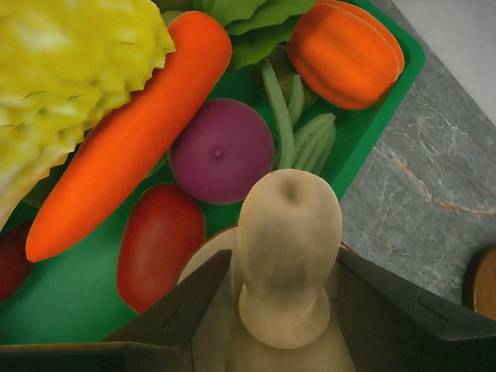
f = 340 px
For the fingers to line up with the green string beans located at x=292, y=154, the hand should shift 19 millimetres to the right.
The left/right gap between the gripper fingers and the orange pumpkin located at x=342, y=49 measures 51 millimetres to the right.
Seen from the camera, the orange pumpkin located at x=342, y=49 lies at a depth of 211 millimetres.
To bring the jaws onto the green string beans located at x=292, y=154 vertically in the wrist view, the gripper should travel 14 millimetres up.
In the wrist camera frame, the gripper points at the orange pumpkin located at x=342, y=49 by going up.
